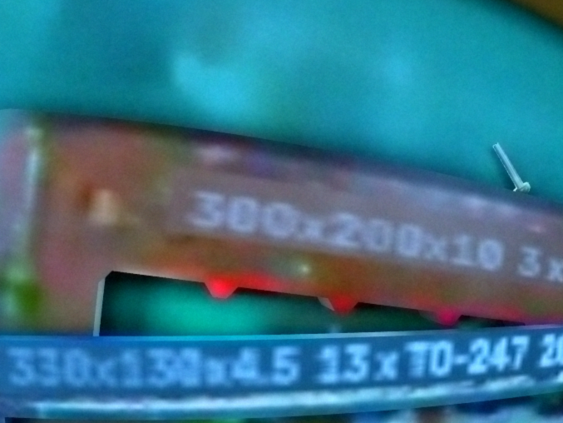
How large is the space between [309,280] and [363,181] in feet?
0.074

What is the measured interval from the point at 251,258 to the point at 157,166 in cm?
2.5

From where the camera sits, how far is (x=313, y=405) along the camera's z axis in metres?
0.100

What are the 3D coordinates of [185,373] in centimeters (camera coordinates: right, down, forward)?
(-1.8, 3.0, 9.5)

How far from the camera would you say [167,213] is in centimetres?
10.0

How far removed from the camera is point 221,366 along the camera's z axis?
96mm

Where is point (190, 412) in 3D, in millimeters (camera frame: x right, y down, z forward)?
(-17, 38, 95)

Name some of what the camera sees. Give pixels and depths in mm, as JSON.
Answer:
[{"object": "reddish-brown flat plate", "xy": [46, 220], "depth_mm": 95}]

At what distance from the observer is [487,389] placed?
10.8 cm

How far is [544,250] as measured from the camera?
11.7 cm

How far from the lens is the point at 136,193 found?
9.9 cm

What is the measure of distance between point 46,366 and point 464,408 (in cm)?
9.0

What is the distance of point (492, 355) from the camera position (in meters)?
0.108

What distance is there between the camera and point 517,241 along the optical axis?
0.115 meters
